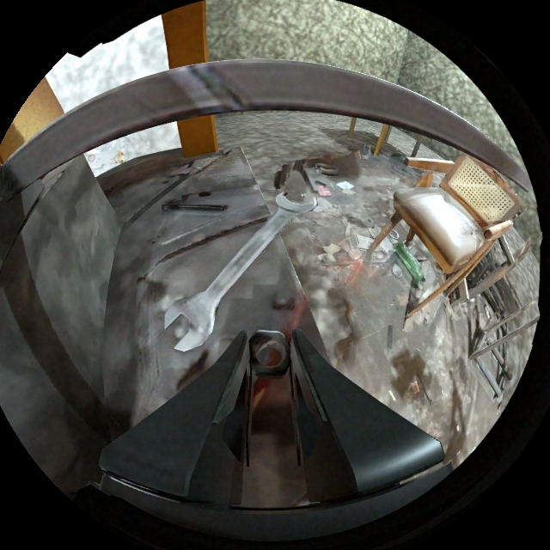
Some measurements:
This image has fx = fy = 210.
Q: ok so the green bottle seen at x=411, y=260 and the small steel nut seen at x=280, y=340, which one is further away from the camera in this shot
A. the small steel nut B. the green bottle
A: B
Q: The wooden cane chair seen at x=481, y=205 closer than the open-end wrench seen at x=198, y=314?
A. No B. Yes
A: A
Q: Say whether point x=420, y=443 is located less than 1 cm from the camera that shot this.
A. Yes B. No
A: B
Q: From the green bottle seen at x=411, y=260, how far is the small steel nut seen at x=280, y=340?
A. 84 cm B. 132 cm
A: B
